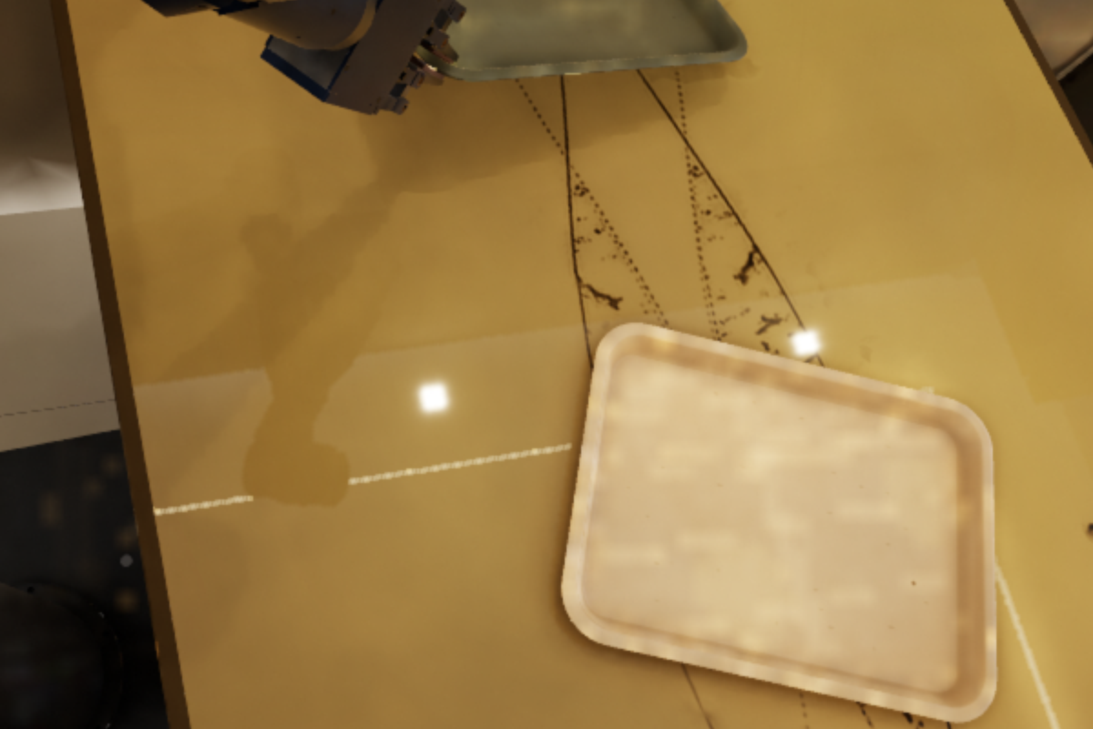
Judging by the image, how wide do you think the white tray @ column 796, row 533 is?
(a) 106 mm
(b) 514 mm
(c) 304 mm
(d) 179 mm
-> (c)
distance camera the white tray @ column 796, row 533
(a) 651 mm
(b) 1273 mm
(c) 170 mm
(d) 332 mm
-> (a)
